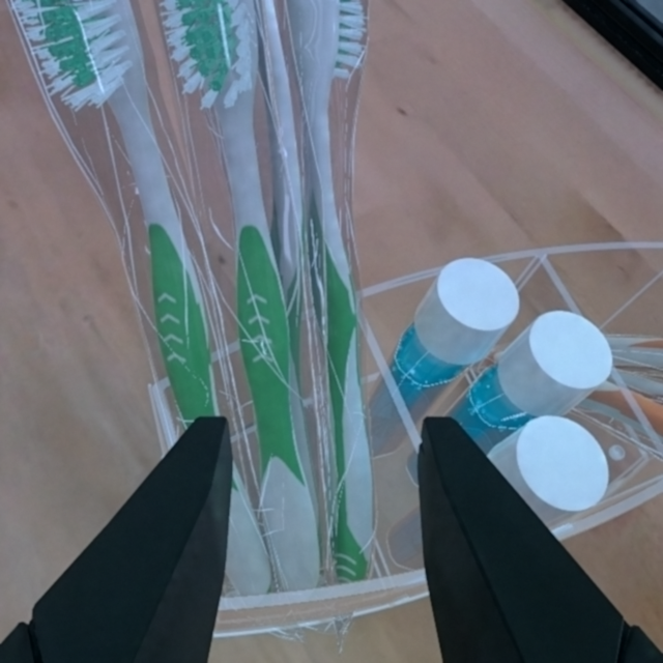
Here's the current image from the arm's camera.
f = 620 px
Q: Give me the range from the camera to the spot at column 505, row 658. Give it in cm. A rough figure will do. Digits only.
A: 5
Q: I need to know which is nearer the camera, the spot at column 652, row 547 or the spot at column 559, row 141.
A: spot at column 652, row 547
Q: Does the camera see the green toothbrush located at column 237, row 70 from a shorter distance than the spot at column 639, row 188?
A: yes
